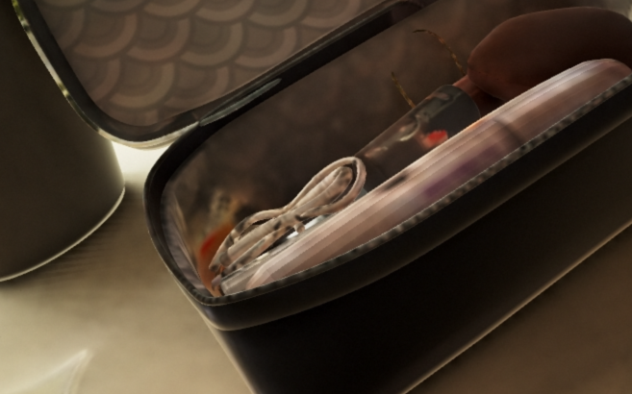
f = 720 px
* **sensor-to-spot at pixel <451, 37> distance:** 10.9 in
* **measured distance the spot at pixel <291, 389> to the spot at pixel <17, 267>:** 8.3 in
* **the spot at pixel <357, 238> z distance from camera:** 6.9 in
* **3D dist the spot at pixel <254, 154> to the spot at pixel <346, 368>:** 4.5 in
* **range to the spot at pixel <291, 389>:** 6.6 in
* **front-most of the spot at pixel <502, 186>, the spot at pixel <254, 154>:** the spot at pixel <502, 186>
